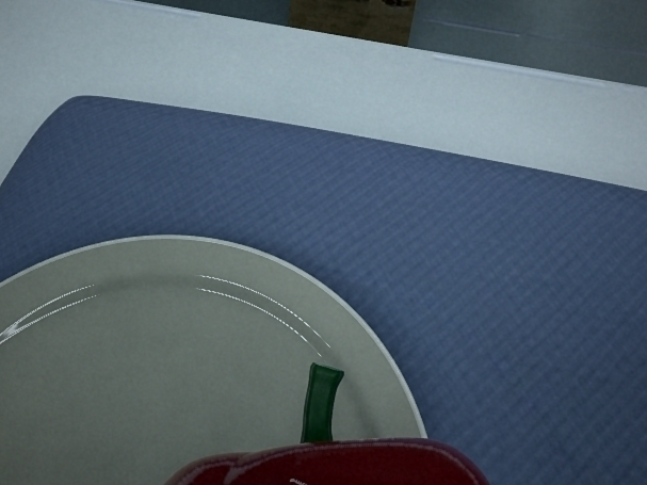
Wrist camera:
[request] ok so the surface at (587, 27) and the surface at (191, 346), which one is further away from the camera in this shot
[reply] surface at (587, 27)
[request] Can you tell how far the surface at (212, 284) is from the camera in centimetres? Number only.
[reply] 23.6
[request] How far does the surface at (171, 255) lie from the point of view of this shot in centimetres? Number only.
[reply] 23.8
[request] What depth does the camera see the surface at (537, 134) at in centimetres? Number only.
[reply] 35.9
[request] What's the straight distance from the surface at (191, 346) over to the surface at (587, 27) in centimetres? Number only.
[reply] 155.4
